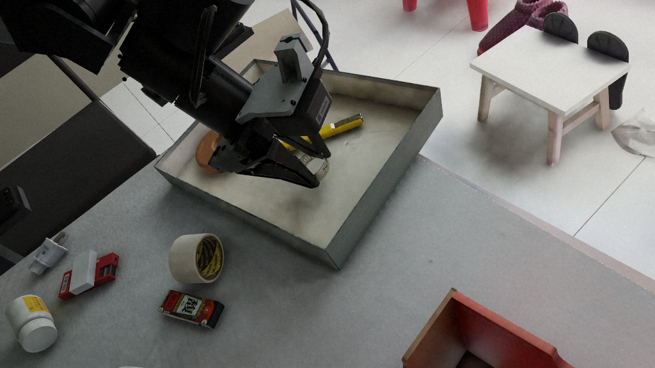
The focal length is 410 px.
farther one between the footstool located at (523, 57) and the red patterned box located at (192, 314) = footstool
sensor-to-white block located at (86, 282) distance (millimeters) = 459
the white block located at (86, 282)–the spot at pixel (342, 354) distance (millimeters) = 310
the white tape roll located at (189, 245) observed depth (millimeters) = 400
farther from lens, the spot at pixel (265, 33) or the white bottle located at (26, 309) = spot at pixel (265, 33)
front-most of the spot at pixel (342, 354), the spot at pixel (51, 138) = spot at pixel (342, 354)
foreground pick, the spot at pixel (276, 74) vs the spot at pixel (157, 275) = spot at pixel (276, 74)
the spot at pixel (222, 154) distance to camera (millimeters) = 363
